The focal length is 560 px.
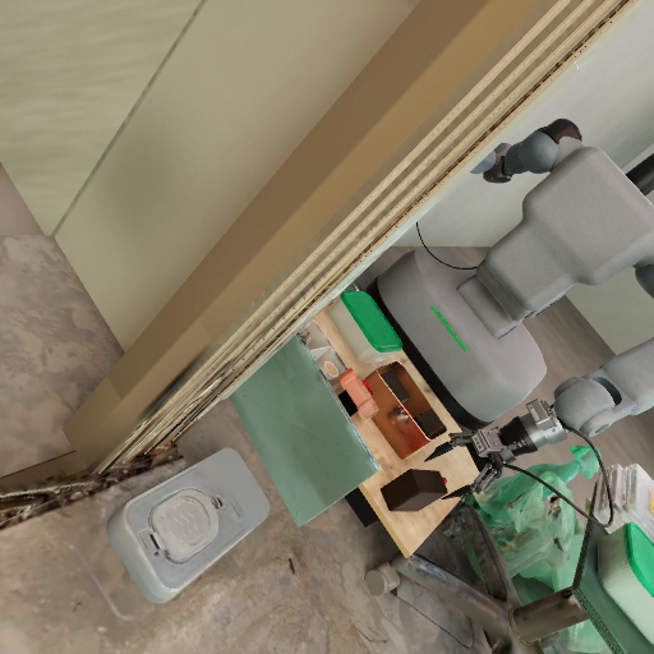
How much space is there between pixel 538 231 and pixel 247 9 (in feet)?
3.023

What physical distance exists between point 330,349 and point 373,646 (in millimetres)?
561

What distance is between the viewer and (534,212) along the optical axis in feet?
4.681

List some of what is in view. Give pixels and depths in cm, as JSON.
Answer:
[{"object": "green lidded tub", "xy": [363, 353], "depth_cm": 132.2}, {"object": "green-lidded tub", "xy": [623, 584], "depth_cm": 87.1}, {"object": "orange digital multimeter", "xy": [367, 405], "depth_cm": 100.6}]

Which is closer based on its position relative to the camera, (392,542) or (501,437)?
(501,437)

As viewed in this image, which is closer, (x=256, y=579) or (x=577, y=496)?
(x=256, y=579)

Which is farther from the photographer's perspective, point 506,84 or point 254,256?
point 254,256

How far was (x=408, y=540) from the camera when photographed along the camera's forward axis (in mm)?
1044

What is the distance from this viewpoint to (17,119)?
3.690ft

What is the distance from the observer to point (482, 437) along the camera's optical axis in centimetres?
97.1

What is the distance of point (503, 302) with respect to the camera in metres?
1.580

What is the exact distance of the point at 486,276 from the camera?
62.65 inches

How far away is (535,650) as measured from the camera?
3.608 feet

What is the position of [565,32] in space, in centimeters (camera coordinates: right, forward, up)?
(23.9, 56.6, 29.6)

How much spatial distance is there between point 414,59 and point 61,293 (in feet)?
2.594

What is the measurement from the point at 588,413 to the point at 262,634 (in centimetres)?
64.0

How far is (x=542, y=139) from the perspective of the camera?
1420 mm

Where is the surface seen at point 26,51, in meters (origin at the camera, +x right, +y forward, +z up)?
(-0.580, 1.087, 0.530)
